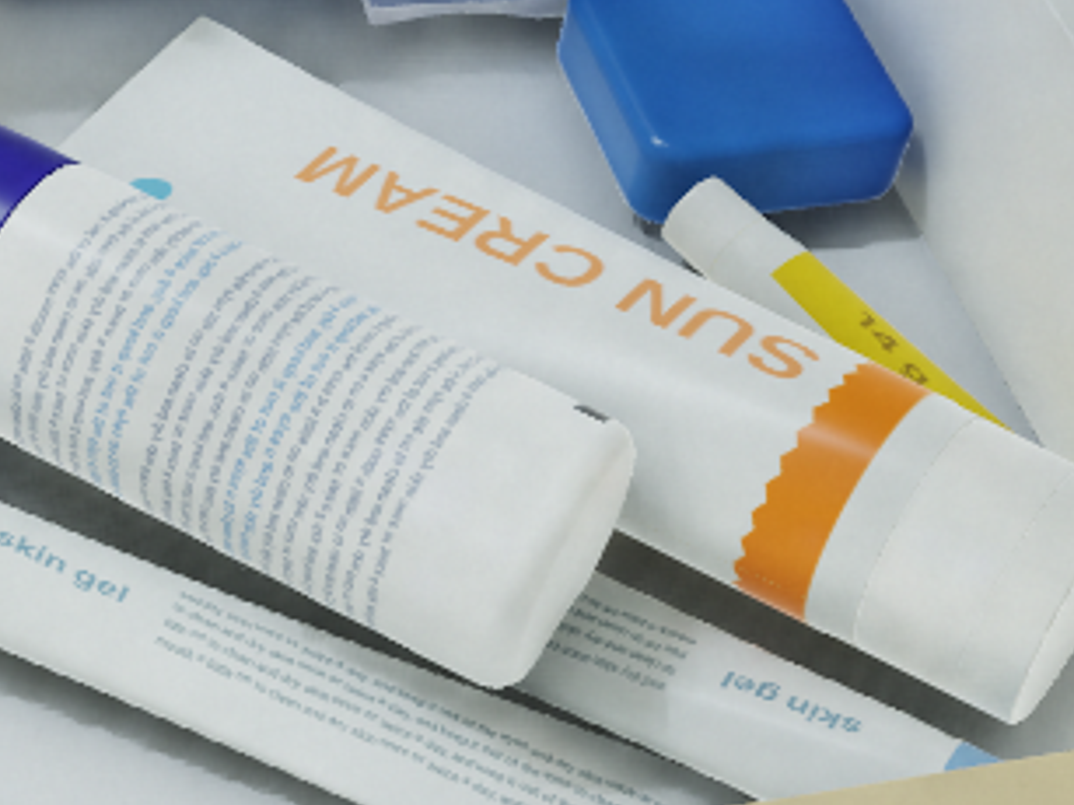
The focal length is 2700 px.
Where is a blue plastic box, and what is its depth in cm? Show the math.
Location: (795, 85)
Edge pixels: (577, 103), (888, 73)
Size in the image = sqrt((888 - 577)^2 + (103 - 73)^2) = 312 px
Real size: about 4.7 cm
Distance from the camera = focal length * real size / size in the image = 2700 * 4.7 / 312 = 40.7 cm
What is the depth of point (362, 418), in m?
0.331
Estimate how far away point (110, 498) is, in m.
0.368
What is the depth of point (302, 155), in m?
0.393
